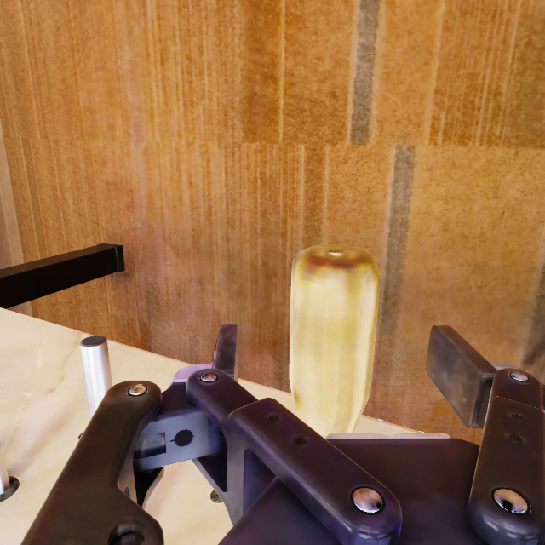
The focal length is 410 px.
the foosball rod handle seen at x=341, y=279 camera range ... 15.0 cm
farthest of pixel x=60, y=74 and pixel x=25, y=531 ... Pixel x=60, y=74
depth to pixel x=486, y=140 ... 81.9 cm
